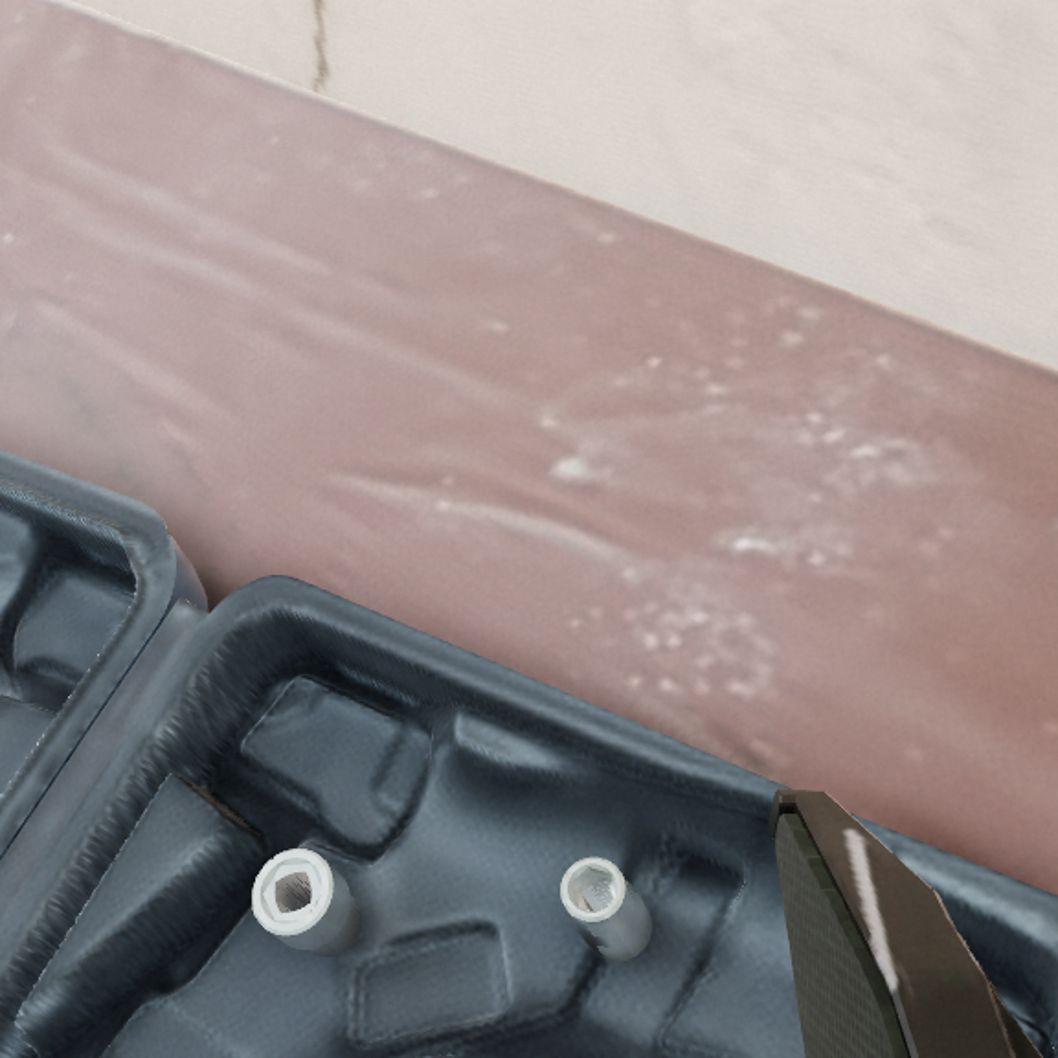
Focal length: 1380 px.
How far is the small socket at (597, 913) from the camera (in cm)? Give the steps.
True size ≈ 1.3 cm
Edges: (574, 927), (636, 891)
Size in the image = √((636 − 574)² + (927 − 891)²) = 72 px
Depth = focal length × true size ÷ size in the image = 1380 × 1.3 ÷ 72 = 24.9 cm
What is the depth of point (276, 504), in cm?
33.7
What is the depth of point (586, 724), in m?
0.255
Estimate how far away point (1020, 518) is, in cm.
27.5
